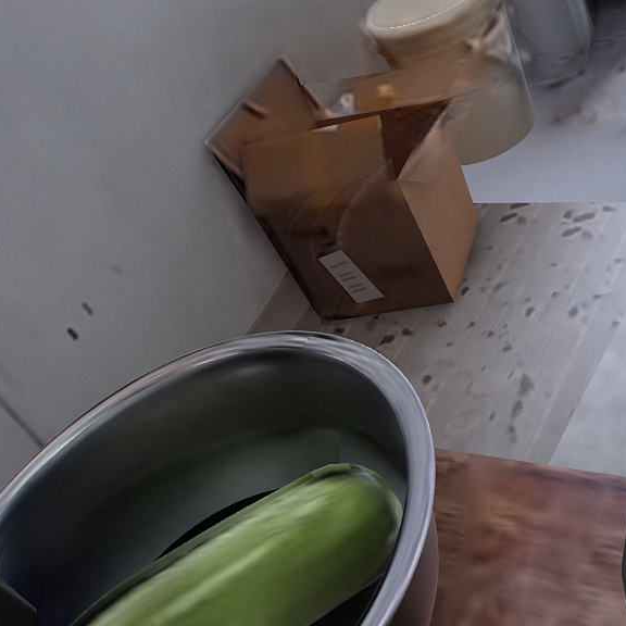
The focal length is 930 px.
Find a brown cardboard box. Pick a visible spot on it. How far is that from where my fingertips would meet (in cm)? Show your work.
Where the fingertips would meet: pixel (309, 531), depth ≈ 12.9 cm
Brown cardboard box: pixel (323, 167), depth ≈ 170.4 cm
Forward = object depth - fingertip depth = 170.4 - 12.9 = 157.5 cm
Right of the fingertips ≈ -6.0 cm
Down from the fingertips ≈ -29.7 cm
Straight-line distance = √(forward² + right² + down²) = √(157.5² + (-6.0)² + (-29.7)²) = 160.4 cm
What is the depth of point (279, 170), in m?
1.740
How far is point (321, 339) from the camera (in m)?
0.484
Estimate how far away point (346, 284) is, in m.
1.858
